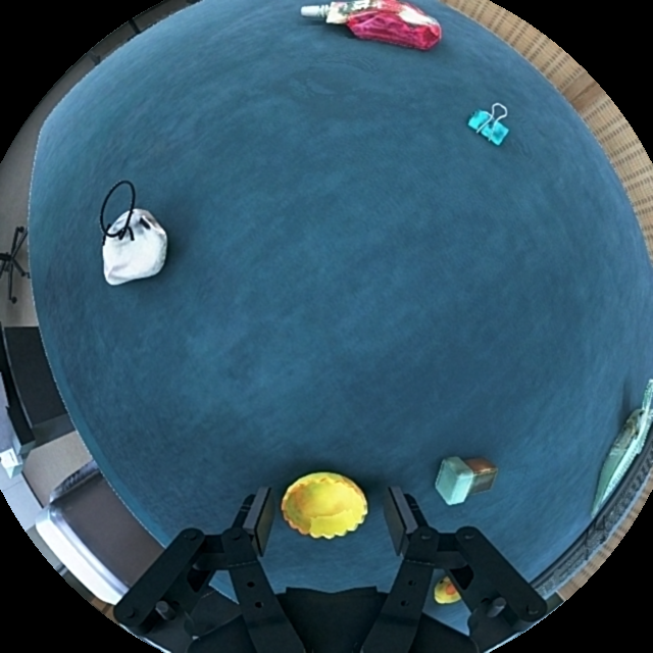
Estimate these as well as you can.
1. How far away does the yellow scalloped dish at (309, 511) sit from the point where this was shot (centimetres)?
12.0
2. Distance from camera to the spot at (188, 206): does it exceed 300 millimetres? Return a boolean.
false
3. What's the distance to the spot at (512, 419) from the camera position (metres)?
0.128
